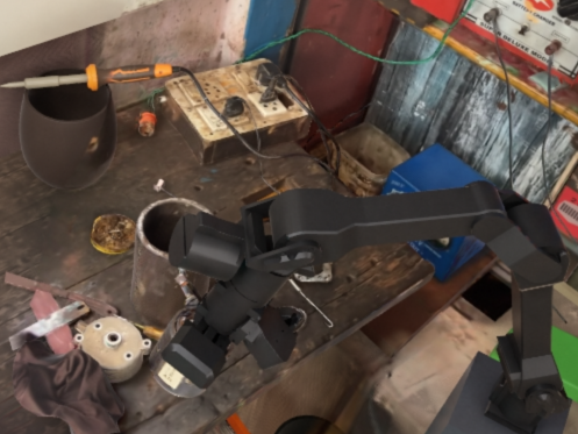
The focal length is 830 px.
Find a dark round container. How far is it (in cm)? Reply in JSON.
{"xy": [70, 154], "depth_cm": 124.9}
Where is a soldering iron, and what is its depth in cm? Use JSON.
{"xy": [102, 78], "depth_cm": 126.6}
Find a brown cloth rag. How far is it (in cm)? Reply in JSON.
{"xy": [56, 384], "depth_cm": 100.8}
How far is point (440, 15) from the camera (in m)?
1.526
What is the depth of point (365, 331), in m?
1.570
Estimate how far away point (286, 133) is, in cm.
145.4
